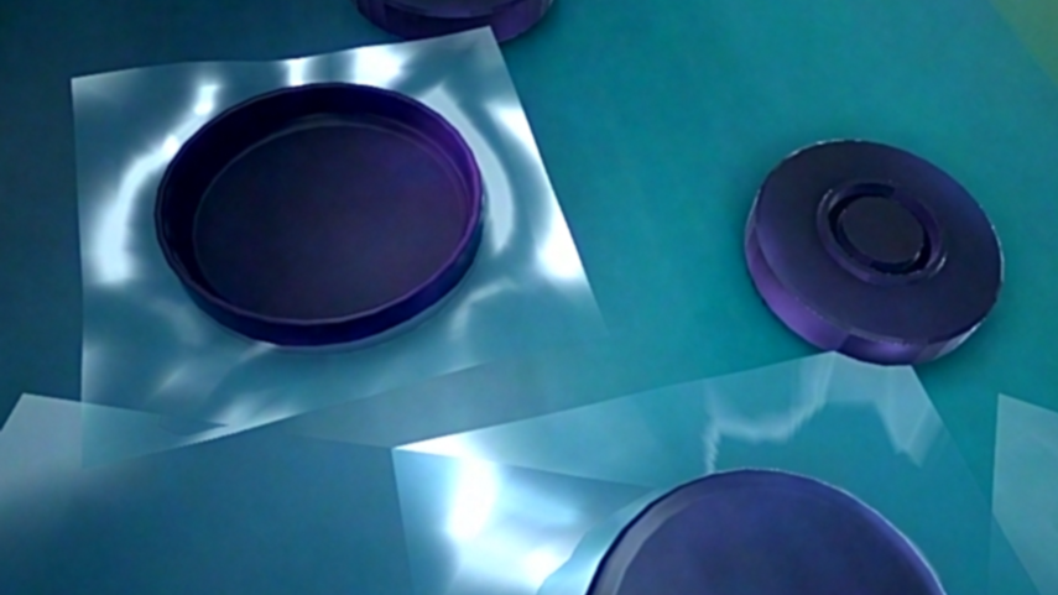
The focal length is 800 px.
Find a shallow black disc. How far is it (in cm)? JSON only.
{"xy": [334, 271], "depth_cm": 16.0}
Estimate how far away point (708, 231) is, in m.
0.181
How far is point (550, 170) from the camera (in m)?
0.185
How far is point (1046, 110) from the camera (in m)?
0.219
